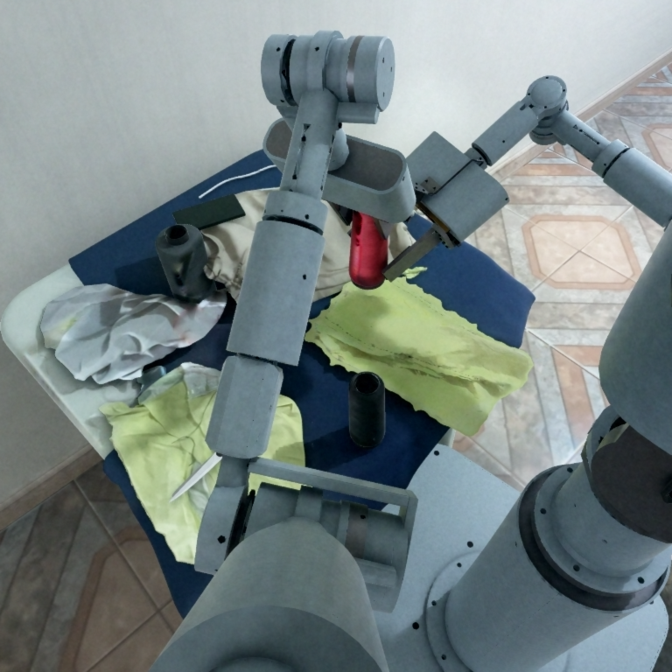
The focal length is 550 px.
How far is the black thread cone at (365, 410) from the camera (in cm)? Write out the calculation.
Actual span: about 4.8 cm
Opposite edges: (349, 410), (384, 410)
Apparent span = 384 - 349 = 35 px
Distance from the camera = focal length * actual span / apparent span = 550 * 4.8 / 35 = 75.4 cm
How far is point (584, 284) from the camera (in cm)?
198.6
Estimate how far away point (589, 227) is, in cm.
216.9
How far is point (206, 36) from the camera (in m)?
1.072
